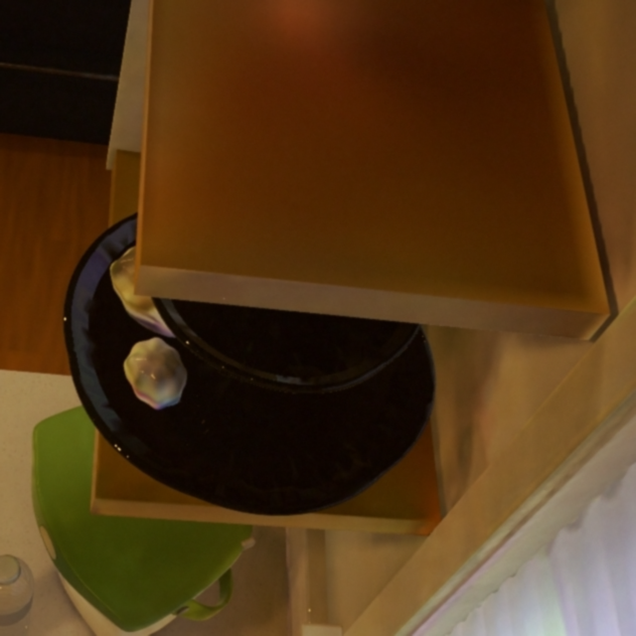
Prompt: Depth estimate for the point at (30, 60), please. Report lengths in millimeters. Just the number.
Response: 2659

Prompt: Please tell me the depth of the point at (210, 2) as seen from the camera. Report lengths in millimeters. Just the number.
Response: 852

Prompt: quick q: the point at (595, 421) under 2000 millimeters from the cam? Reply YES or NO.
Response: YES

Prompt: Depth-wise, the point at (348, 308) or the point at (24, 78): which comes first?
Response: point at (348, 308)

